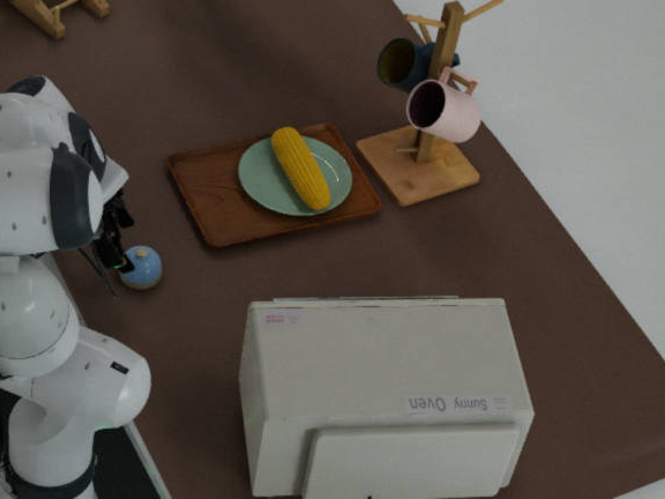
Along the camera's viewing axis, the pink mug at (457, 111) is 2.5 metres out.
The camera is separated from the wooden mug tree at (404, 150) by 2.6 metres.
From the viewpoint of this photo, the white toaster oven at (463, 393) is 2.1 metres away.
